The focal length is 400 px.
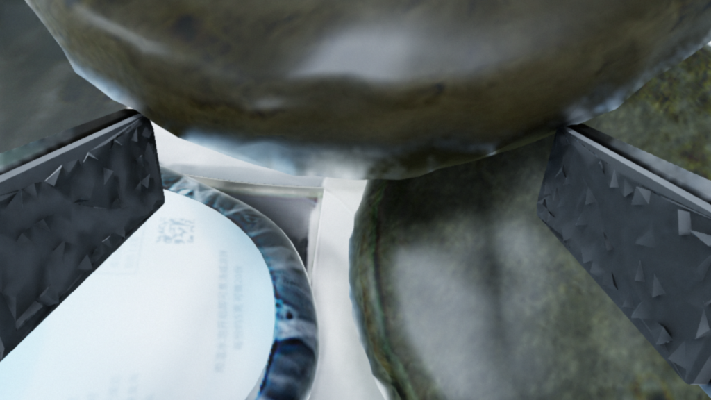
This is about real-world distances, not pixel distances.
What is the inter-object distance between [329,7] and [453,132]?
0.102ft

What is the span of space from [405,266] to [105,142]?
0.10 meters

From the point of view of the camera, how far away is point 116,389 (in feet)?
0.52

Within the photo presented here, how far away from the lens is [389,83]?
67 millimetres

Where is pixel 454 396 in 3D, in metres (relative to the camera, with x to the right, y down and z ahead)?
(0.030, 0.060, 0.122)

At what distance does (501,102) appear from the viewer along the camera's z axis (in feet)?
0.23

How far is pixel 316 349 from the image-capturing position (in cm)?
20.7

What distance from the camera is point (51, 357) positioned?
0.16m

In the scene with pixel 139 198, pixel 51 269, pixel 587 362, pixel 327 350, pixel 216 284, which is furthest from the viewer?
pixel 327 350

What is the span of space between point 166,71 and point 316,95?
2.7 centimetres

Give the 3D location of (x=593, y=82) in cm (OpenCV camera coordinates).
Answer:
(4.3, -2.1, 7.1)

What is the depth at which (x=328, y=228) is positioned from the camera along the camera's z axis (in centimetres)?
26.3

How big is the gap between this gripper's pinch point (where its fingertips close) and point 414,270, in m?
0.06

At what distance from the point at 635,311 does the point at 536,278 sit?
0.234ft

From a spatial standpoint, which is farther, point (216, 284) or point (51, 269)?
point (216, 284)

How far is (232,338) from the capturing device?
0.19m

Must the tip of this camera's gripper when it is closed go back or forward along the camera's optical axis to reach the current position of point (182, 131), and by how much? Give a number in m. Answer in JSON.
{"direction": "back", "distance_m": 0.018}

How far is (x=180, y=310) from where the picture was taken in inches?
7.29

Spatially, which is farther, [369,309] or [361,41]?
[369,309]

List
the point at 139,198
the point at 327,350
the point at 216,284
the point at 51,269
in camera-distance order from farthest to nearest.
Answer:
1. the point at 327,350
2. the point at 216,284
3. the point at 139,198
4. the point at 51,269

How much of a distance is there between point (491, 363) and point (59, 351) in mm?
166

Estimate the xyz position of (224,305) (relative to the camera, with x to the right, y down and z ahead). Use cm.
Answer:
(-6.4, 5.2, 19.4)

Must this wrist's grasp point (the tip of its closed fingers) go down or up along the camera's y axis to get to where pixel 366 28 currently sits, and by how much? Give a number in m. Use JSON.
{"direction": "up", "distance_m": 0.020}

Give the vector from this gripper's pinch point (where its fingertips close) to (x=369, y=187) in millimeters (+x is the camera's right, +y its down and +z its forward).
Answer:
(6, 3, 64)

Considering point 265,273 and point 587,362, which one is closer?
point 587,362

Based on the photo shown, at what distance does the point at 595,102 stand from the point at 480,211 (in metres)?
0.07

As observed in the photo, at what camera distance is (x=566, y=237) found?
8.3 cm
